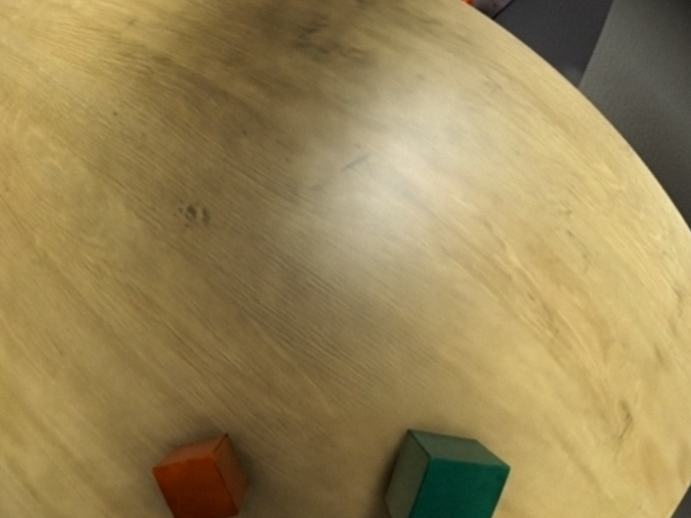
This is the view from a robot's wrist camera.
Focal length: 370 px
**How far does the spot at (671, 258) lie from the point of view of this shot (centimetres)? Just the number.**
24.8

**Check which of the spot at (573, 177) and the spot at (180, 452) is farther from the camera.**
spot at (573, 177)

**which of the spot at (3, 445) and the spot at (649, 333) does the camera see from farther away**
spot at (649, 333)

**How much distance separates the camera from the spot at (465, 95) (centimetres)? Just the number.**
24.8

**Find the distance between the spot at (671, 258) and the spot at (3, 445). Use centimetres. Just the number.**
60.0

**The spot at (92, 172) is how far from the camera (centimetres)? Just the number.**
21.6

